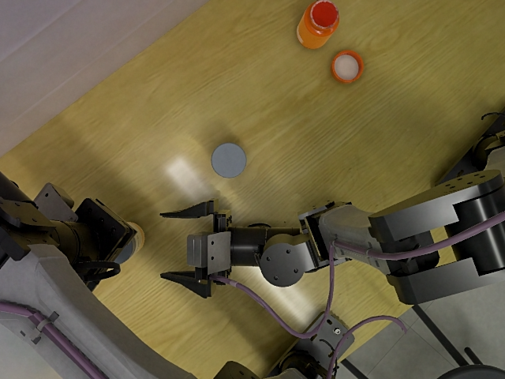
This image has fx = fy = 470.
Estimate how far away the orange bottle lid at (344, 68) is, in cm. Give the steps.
True size ≈ 5.3 cm
Edges: (334, 79), (358, 55)
Apparent size = √((358 − 334)² + (79 − 55)²) = 34 px
Depth = focal length × true size ÷ apparent size = 470 × 5.3 ÷ 34 = 73.3 cm
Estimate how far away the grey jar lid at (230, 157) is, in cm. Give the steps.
True size ≈ 5.0 cm
Edges: (216, 172), (241, 147)
Apparent size = √((241 − 216)² + (172 − 147)²) = 35 px
Depth = focal length × true size ÷ apparent size = 470 × 5.0 ÷ 35 = 67.1 cm
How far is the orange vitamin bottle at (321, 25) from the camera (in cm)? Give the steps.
True size ≈ 5.0 cm
Edges: (302, 16), (333, 32)
Apparent size = √((333 − 302)² + (32 − 16)²) = 35 px
Depth = focal length × true size ÷ apparent size = 470 × 5.0 ÷ 35 = 67.1 cm
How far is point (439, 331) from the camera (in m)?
1.29
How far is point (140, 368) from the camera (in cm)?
34.5
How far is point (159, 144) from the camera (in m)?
0.75
